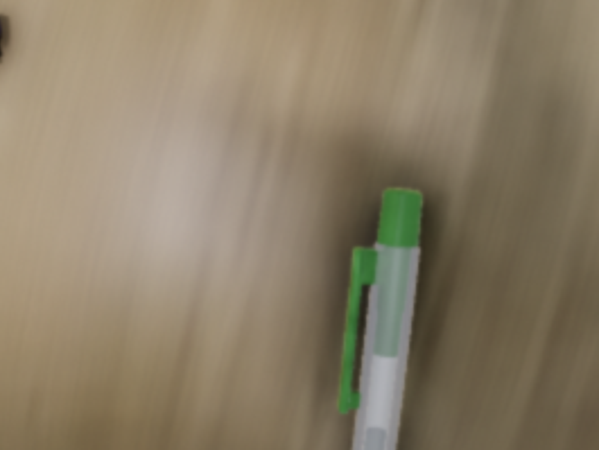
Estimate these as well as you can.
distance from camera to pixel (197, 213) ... 15.3 cm
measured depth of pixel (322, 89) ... 14.8 cm
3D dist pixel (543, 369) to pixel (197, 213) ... 9.3 cm
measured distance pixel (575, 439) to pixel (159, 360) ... 10.8 cm
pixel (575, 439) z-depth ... 15.3 cm
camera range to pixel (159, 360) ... 15.7 cm
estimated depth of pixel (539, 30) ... 14.3 cm
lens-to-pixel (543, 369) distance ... 15.1 cm
